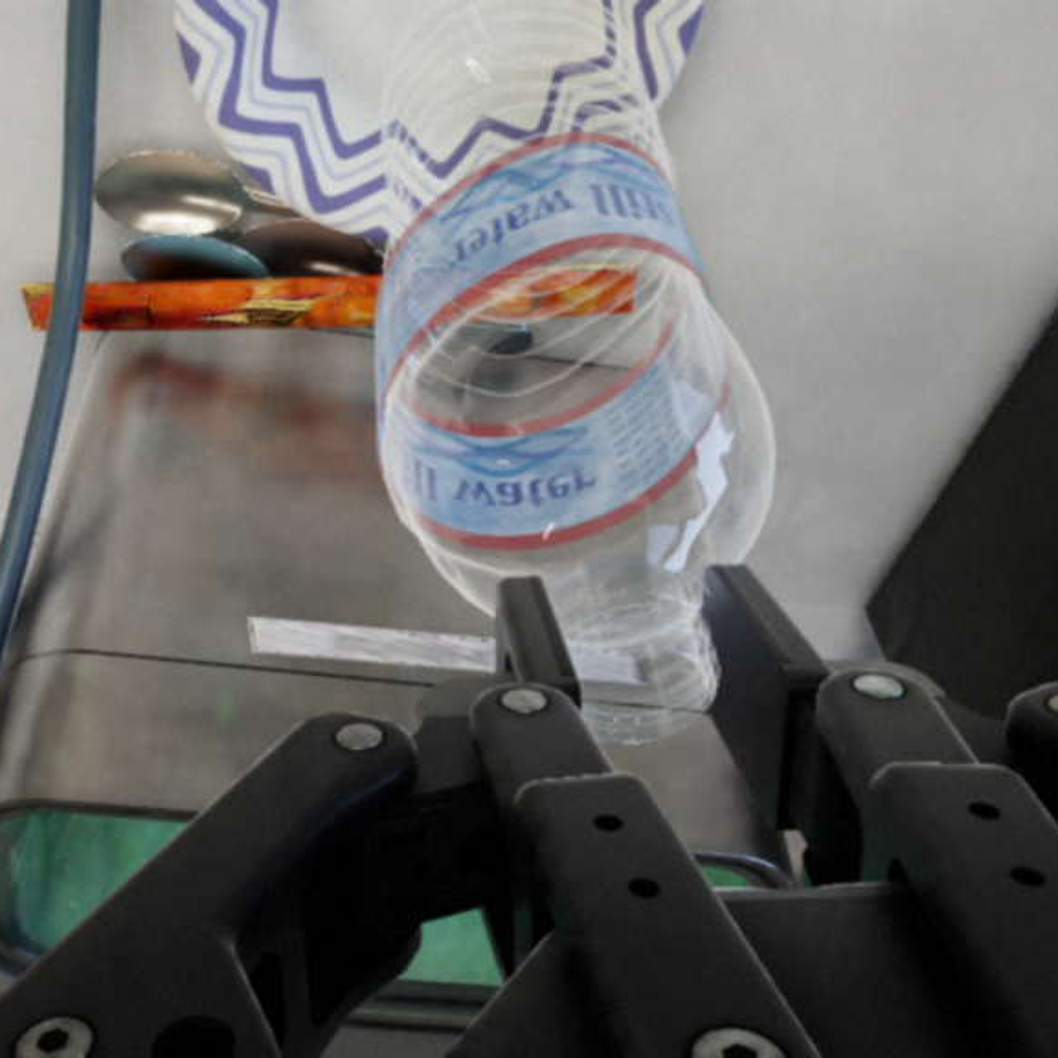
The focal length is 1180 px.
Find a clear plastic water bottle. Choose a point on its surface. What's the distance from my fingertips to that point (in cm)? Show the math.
Where the fingertips would meet: at (619, 631), depth ≈ 17.5 cm
Clear plastic water bottle: at (570, 303), depth ≈ 18.1 cm
Ahead = object depth - fingertip depth = 18.1 - 17.5 = 0.6 cm
Right of the fingertips ≈ -0.6 cm
Down from the fingertips ≈ -5.0 cm
Straight-line distance = sqrt(ahead^2 + right^2 + down^2) = sqrt(0.6^2 + (-0.6)^2 + (-5.0)^2) = 5.1 cm
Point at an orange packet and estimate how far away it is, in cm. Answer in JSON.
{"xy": [322, 300], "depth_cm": 41.0}
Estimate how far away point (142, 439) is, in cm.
39.5
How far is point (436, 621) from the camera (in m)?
0.359
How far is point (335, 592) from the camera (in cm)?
36.1
